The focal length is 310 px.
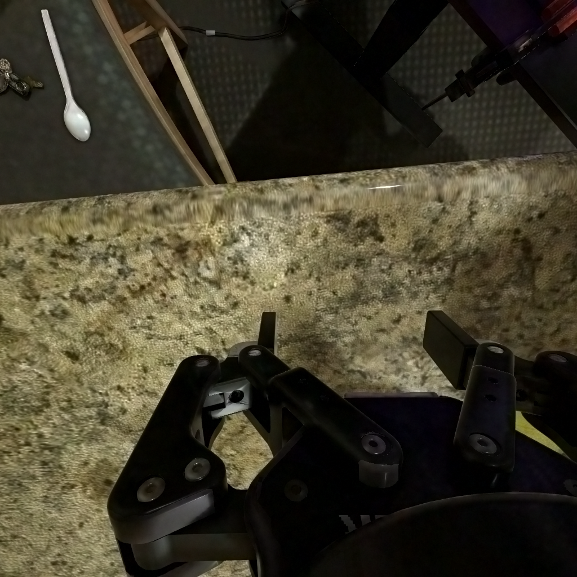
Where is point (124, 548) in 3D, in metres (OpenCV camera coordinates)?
(-0.036, 0.057, 0.069)

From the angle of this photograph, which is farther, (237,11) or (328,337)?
(237,11)

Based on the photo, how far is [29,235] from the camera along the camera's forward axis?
0.228 meters

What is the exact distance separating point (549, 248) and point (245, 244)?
8.65 inches

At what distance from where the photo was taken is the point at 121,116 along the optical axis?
1.628 feet

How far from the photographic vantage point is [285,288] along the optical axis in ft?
0.786

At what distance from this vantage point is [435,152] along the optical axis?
107.5 cm

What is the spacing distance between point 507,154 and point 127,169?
1.184 meters

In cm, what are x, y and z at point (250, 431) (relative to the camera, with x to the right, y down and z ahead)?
(-3.5, 13.1, 28.7)

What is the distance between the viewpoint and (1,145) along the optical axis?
0.501 meters

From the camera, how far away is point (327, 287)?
0.239 meters

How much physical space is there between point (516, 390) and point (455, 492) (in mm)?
68

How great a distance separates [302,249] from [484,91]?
116.7 cm

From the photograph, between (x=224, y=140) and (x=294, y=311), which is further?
(x=224, y=140)

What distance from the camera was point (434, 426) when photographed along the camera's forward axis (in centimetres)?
8.6

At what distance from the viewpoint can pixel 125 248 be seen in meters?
0.230

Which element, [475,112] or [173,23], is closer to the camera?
[173,23]
